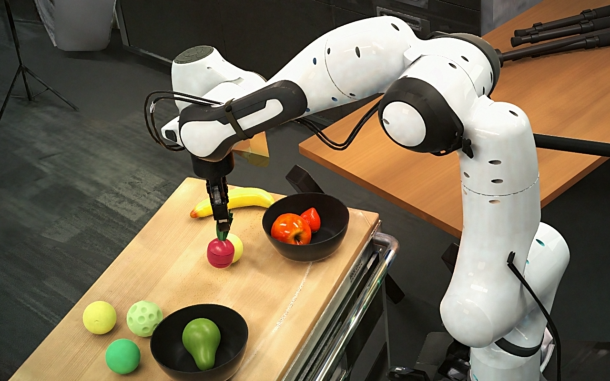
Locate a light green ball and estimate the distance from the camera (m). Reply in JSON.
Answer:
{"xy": [137, 314], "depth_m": 1.915}

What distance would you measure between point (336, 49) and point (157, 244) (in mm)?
791

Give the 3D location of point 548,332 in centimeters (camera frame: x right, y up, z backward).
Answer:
(44.6, -26.0, -196.9)

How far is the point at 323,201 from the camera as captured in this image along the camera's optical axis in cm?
215.7

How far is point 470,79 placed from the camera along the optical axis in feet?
4.84

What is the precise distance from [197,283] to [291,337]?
248mm

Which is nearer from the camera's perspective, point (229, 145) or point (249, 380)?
point (229, 145)

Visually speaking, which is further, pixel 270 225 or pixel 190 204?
pixel 190 204

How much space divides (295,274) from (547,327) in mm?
481

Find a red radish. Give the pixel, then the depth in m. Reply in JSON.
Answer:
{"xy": [224, 245], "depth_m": 1.987}

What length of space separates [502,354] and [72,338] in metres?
0.79

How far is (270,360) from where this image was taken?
6.148 ft

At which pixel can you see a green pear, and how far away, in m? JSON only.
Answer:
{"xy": [198, 333], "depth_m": 1.852}

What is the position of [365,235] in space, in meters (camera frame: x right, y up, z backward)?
(0.121, -0.089, -2.137)

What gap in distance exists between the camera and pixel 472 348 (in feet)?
5.57

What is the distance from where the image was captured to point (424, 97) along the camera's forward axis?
142.4 centimetres

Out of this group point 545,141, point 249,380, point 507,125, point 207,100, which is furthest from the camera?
point 545,141

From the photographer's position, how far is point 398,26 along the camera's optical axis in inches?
59.23

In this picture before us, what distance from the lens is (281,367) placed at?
1.86m

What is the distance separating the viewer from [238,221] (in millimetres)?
2213
